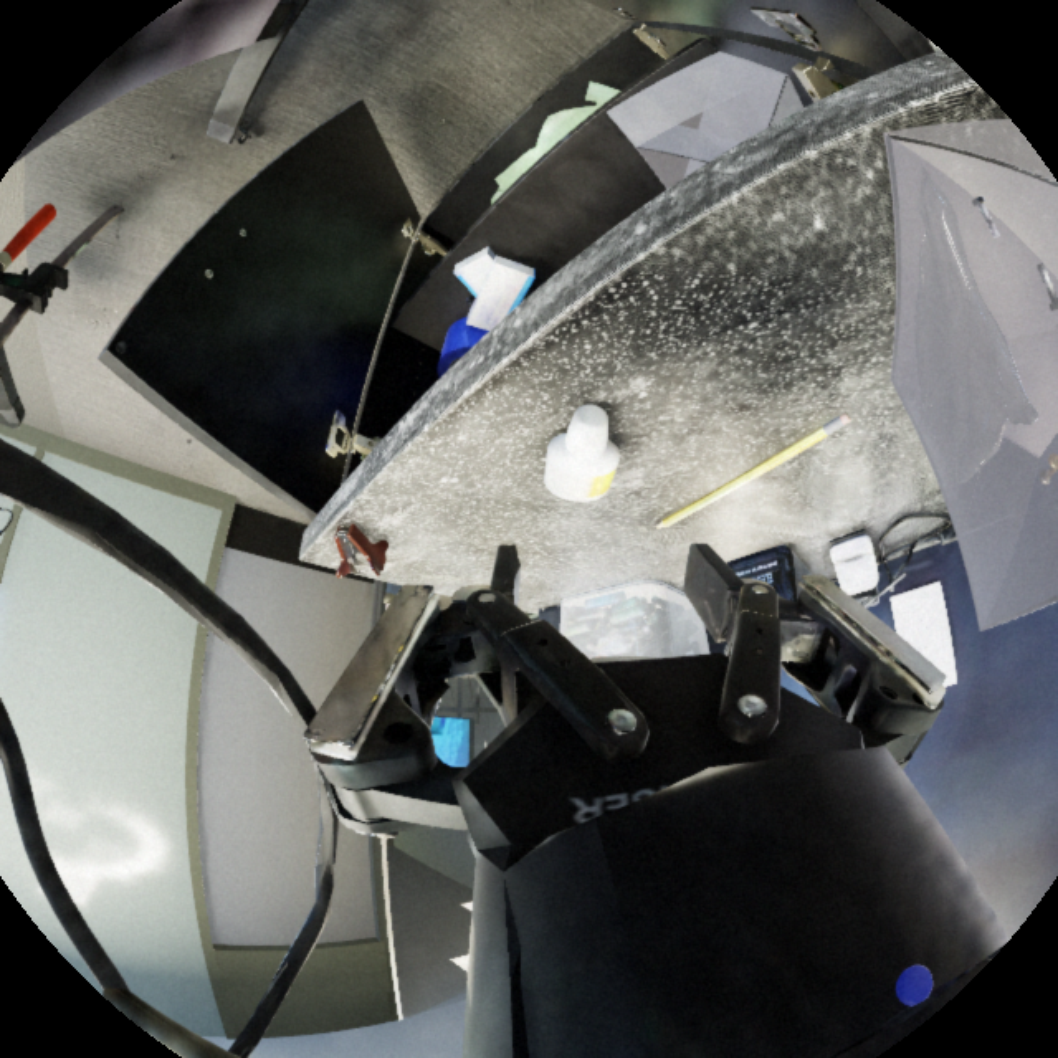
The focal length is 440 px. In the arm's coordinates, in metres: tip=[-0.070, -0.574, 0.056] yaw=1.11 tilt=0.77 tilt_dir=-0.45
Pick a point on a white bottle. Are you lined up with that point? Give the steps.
White bottle: pixel (584, 480)
Spot straight below the gripper: (584, 381)
Error right in the image ≈ 0.003 m
Error up in the image ≈ -0.054 m
Image right, in the arm's axes = (cos(yaw), sin(yaw)) = (cos(1.11), sin(1.11)) = (0.445, 0.896)
Image up, in the arm's axes = (-sin(yaw), cos(yaw)) = (-0.896, 0.445)
Move = error right × image right + error up × image up = 0.003 × (0.445, 0.896) + (-0.054) × (-0.896, 0.445) = (0.050, -0.021) m
Target = tip + move = (-0.070, -0.574) + (0.050, -0.021) = (-0.020, -0.595) m
Length of the move = √(0.050² + (-0.021)²) = 0.054 m
Lined up (within 0.02 m)? 0.054 ≥ 0.02, so no
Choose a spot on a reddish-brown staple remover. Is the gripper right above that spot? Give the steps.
Reddish-brown staple remover: pixel (376, 556)
Spot straight below the gripper: (584, 381)
Error right in the image ≈ -0.166 m
Error up in the image ≈ -0.192 m
Image right, in the arm's axes = (cos(yaw), sin(yaw)) = (cos(1.11), sin(1.11)) = (0.445, 0.896)
Image up, in the arm's axes = (-sin(yaw), cos(yaw)) = (-0.896, 0.445)
Move = error right × image right + error up × image up = -0.166 × (0.445, 0.896) + (-0.192) × (-0.896, 0.445) = (0.098, -0.234) m
Target = tip + move = (-0.070, -0.574) + (0.098, -0.234) = (0.028, -0.808) m
Length of the move = √(0.098² + (-0.234)²) = 0.254 m
Lined up (within 0.02 m)? 0.254 ≥ 0.02, so no
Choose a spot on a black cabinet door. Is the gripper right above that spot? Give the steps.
Black cabinet door: pixel (242, 346)
Spot straight below the gripper: (584, 381)
Error right in the image ≈ -0.294 m
Error up in the image ≈ -0.061 m (as if seen from straight overhead; perspective puts the point's pixel above the landing spot)
Image right, in the arm's axes = (cos(yaw), sin(yaw)) = (cos(1.11), sin(1.11)) = (0.445, 0.896)
Image up, in the arm's axes = (-sin(yaw), cos(yaw)) = (-0.896, 0.445)
Move = error right × image right + error up × image up = -0.294 × (0.445, 0.896) + (-0.061) × (-0.896, 0.445) = (-0.076, -0.291) m
Target = tip + move = (-0.070, -0.574) + (-0.076, -0.291) = (-0.146, -0.865) m
Length of the move = √((-0.076)² + (-0.291)²) = 0.301 m
Lined up (within 0.02 m)? 0.301 ≥ 0.02, so no
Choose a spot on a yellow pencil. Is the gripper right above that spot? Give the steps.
Yellow pencil: pixel (819, 437)
Spot straight below the gripper: (584, 381)
Error right in the image ≈ 0.156 m
Error up in the image ≈ -0.027 m
Image right, in the arm's axes = (cos(yaw), sin(yaw)) = (cos(1.11), sin(1.11)) = (0.445, 0.896)
Image up, in the arm's axes = (-sin(yaw), cos(yaw)) = (-0.896, 0.445)
Move = error right × image right + error up × image up = 0.156 × (0.445, 0.896) + (-0.027) × (-0.896, 0.445) = (0.094, 0.128) m
Target = tip + move = (-0.070, -0.574) + (0.094, 0.128) = (0.024, -0.446) m
Length of the move = √(0.094² + 0.128²) = 0.159 m
Lined up (within 0.02 m)? 0.159 ≥ 0.02, so no
